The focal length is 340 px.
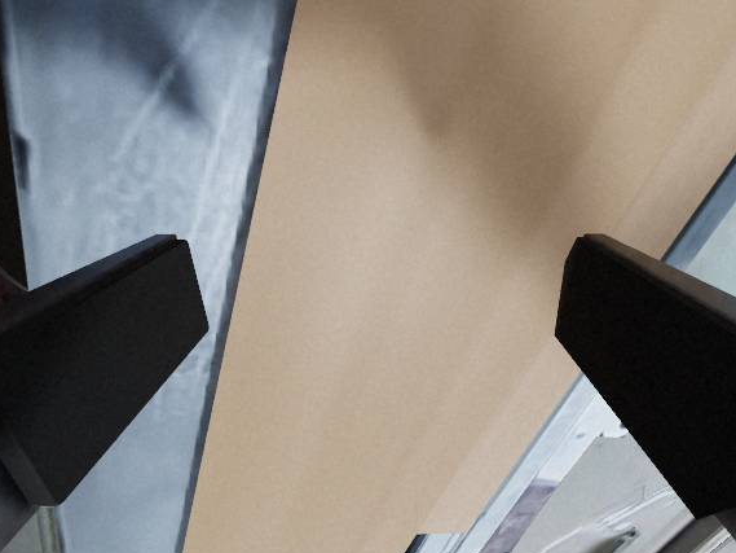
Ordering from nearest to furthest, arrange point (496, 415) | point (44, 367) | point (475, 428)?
point (44, 367) → point (475, 428) → point (496, 415)

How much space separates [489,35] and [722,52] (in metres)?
0.100

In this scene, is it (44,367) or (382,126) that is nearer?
(44,367)

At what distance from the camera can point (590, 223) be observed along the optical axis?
0.154 metres

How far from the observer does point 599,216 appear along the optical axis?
15.3 centimetres

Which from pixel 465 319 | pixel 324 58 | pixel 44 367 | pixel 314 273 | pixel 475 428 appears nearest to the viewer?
pixel 44 367

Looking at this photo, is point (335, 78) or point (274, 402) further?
point (274, 402)

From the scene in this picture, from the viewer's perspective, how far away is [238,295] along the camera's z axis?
147mm

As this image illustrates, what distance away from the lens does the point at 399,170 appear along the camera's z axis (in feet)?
0.429

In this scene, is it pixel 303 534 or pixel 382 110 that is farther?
pixel 303 534

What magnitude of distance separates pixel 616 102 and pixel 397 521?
0.284 m

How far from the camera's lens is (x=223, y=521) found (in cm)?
21.7

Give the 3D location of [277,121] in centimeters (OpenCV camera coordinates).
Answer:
(-3.1, -5.3, 11.7)

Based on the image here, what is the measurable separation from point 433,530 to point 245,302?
0.275 meters

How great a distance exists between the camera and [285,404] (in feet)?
0.589

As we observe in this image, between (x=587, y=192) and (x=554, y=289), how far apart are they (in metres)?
0.050

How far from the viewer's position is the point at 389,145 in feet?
0.413

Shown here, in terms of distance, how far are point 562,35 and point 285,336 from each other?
0.530ft

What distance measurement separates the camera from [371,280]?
15.2 cm

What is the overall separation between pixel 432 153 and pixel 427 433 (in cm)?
16.3

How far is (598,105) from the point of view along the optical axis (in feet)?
0.424

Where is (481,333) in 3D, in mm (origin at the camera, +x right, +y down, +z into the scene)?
(60, 30, 176)

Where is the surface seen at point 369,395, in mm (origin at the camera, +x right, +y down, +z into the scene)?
(1, 64, 185)
